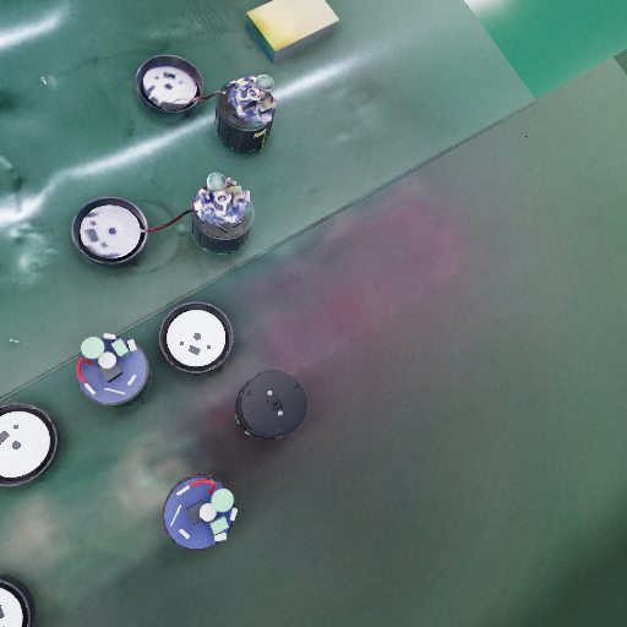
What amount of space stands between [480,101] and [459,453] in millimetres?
414

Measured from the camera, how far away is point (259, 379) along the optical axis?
0.45 m

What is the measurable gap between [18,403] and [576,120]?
692 mm

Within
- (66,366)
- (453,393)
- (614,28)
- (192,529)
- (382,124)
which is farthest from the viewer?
(614,28)

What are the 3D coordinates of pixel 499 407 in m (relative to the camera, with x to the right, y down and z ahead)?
(0.193, 0.097, 0.569)

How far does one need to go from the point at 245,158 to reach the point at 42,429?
32.3cm

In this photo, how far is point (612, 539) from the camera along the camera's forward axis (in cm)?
56.3

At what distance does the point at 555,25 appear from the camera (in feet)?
2.33

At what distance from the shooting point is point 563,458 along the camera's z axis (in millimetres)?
572

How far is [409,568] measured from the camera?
511 millimetres

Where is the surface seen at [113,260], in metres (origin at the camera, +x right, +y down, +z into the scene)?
(-0.188, -0.050, 0.513)

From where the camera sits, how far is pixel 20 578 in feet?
1.45

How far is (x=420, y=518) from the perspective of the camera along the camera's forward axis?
52.4 cm

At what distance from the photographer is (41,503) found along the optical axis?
1.502 feet

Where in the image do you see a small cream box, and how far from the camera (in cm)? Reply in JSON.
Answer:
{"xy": [282, 31], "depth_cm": 59.2}

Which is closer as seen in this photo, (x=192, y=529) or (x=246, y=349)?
(x=192, y=529)

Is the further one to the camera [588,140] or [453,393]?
[588,140]

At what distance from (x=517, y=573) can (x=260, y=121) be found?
0.51 m
